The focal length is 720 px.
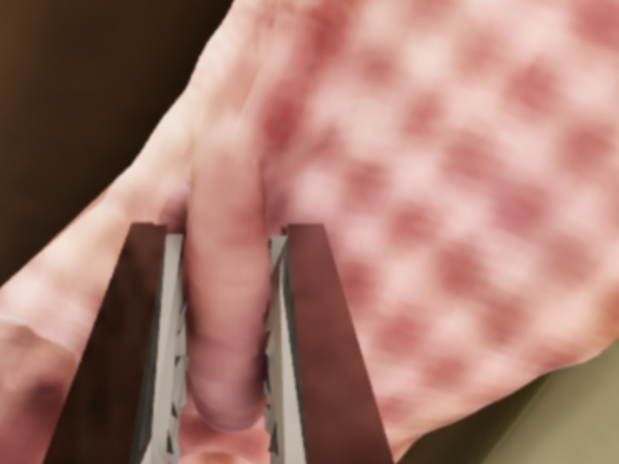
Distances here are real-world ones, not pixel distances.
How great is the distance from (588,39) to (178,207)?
0.051 m

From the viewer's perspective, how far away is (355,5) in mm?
83

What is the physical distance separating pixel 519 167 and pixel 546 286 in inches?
0.61

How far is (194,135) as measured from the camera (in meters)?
0.086

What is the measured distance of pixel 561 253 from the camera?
9.0 cm

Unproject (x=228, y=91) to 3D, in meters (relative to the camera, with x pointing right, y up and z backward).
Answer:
(-0.010, 0.017, -0.084)

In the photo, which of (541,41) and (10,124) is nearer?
(541,41)

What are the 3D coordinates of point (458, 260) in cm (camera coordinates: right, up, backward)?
(1.8, -0.3, -9.2)

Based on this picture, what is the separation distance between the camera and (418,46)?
85 mm

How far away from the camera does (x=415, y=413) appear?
105 mm

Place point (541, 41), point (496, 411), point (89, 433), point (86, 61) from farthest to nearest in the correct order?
point (496, 411) → point (86, 61) → point (541, 41) → point (89, 433)

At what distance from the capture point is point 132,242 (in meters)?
0.082

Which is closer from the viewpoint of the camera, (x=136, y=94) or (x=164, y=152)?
(x=164, y=152)

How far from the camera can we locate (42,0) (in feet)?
0.362

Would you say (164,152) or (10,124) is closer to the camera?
(164,152)

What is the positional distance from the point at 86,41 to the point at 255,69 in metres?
0.047

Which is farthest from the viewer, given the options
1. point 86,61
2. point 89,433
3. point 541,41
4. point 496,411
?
point 496,411

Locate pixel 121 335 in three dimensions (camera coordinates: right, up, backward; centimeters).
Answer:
(-1.9, -1.0, -6.9)

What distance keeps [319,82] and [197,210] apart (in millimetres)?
22

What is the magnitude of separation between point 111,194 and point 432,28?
0.146 feet

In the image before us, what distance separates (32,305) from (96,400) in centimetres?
4.3

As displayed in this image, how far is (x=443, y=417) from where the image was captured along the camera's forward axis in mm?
109

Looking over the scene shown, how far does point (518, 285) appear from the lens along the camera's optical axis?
0.092 metres
